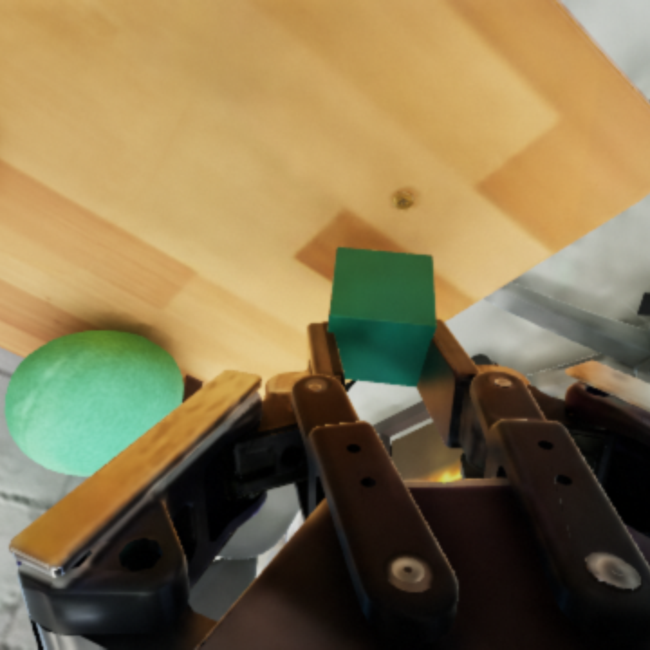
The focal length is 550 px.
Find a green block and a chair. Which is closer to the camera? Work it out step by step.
Green block: pixel (383, 318), depth ≈ 14.9 cm
Chair: pixel (643, 352), depth ≈ 84.3 cm
Comparison: 14.9 < 84.3
Closer to the camera: green block
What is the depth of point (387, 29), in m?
0.139
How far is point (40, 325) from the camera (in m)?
0.251
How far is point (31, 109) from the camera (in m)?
0.168
